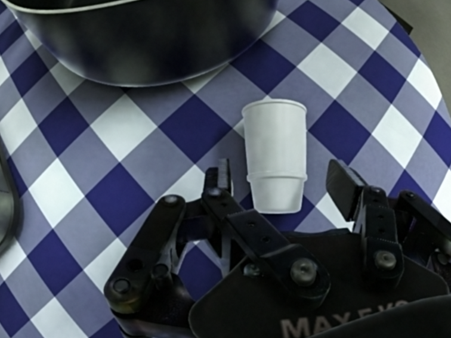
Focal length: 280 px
### In the wrist camera image, what side-to-side and up-down translation aligns the tool tip with the spot at x=336, y=50 in millimetres? Number only. Count right and up as positive.
72, 71

### In the wrist camera image, what side-to-side and up-down translation aligns the tool tip with the spot at x=140, y=174 in millimetres? Number only. Use signs: + is right and up.
-96, -21

### I need to center on the spot at x=440, y=163. Shift left or right?
right

### Along the tool's pointing axis, how far past the tip is the spot at x=140, y=174 in millimetres? Number only.
30

### Along the gripper's axis, how far is the spot at x=336, y=50 ahead of the jaws in millimetres? Number only.
101

### How far ahead of your fingertips is the spot at x=440, y=163, counting only the way the gripper faces in millimetres? Number only.
34

